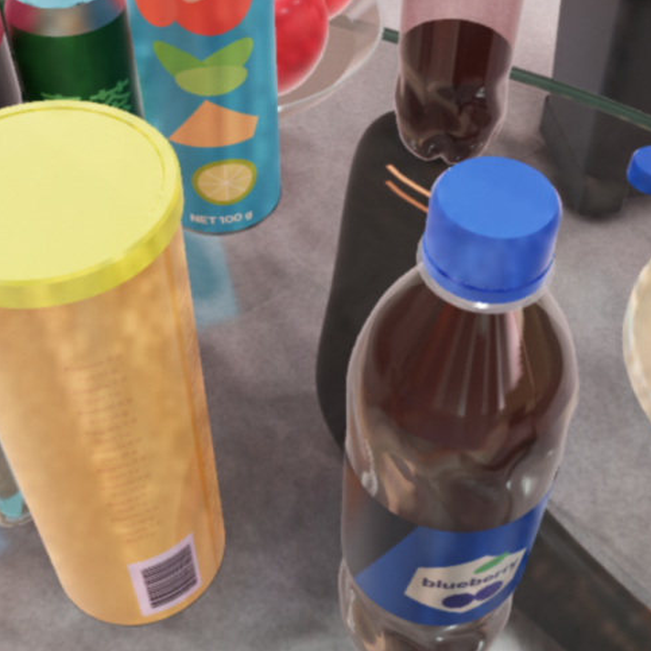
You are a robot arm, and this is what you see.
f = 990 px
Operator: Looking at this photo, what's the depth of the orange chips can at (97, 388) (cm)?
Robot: 27.4 cm.
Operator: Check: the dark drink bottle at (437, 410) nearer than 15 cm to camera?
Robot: No.
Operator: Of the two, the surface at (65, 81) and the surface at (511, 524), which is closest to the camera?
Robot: The surface at (511, 524).
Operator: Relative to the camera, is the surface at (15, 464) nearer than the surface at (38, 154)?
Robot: No.
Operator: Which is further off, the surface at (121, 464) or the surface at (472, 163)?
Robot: The surface at (121, 464).
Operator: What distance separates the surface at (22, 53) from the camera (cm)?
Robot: 47.5 cm.
